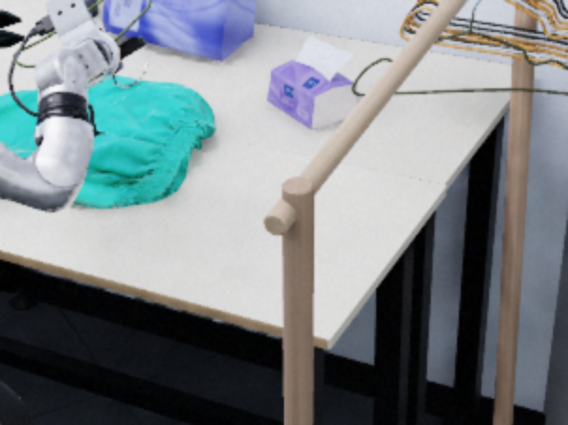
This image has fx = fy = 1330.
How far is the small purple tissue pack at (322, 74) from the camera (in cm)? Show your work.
Physical size ≈ 12.5 cm
Endpoints: (293, 118), (339, 49)
Size in pixels = sqrt((339 - 293)^2 + (118 - 49)^2) = 83 px
Distance from the camera = focal length * physical size / size in pixels = 1330 * 12.5 / 83 = 200.3 cm
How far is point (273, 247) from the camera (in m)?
1.788
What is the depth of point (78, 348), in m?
2.936
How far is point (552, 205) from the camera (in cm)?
227.5
